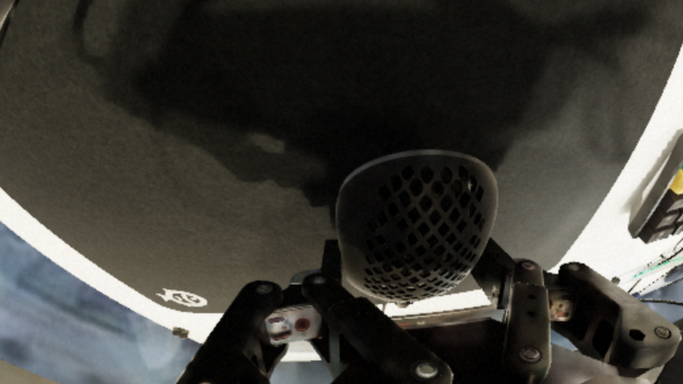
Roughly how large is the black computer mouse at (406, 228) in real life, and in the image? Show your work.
Real size ≈ 6.2 cm
Edges: (336, 228), (492, 228)
Apparent size = 492 − 336 = 156 px
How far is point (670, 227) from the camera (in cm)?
18.8
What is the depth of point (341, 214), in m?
0.128
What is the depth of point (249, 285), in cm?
11.0
